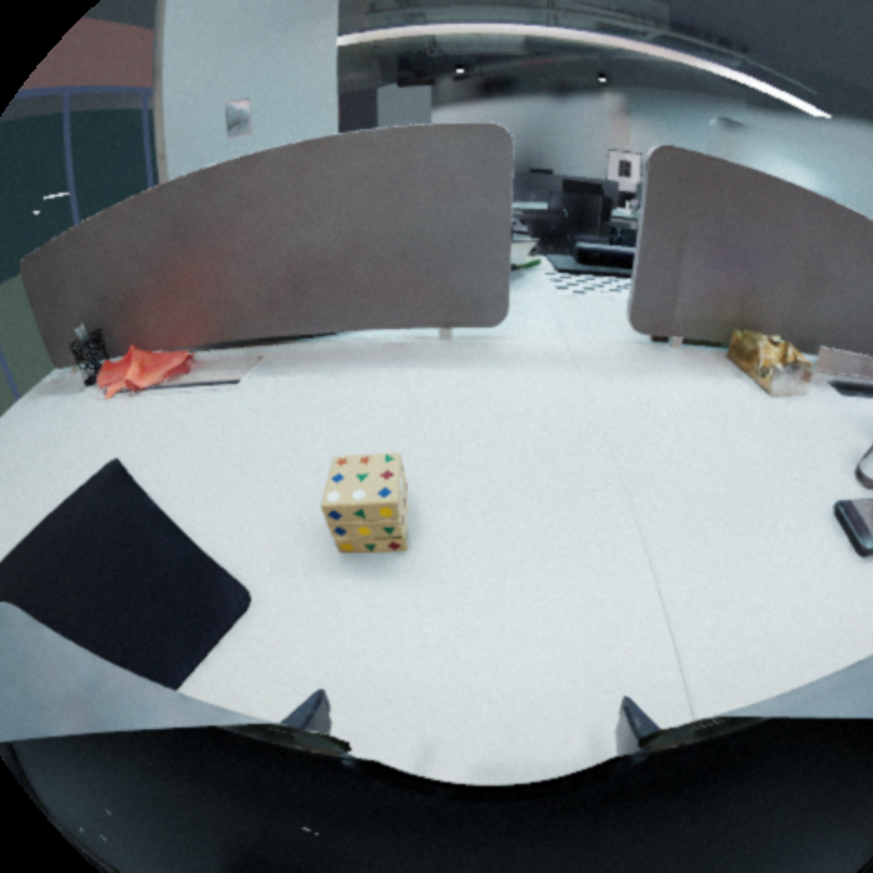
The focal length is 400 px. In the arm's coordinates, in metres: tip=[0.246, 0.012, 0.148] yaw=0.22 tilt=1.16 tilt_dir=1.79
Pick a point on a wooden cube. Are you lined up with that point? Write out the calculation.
Wooden cube: pixel (362, 482)
Going straight down, the gripper lands at: (476, 765)
Error right in the image ≈ -0.088 m
Error up in the image ≈ 0.180 m
Image right, in the arm's axes = (cos(yaw), sin(yaw)) = (cos(0.22), sin(0.22)) = (0.976, 0.218)
Image up, in the arm's axes = (-sin(yaw), cos(yaw)) = (-0.218, 0.976)
Move = error right * image right + error up * image up = -0.088 * (0.976, 0.218) + 0.180 * (-0.218, 0.976) = (-0.125, 0.156) m
Target = tip + move = (0.246, 0.012) + (-0.125, 0.156) = (0.121, 0.168) m
Length of the move = sqrt((-0.125)^2 + 0.156^2) = 0.200 m
Lined up (within 0.02 m)? 0.200 >= 0.02, so no
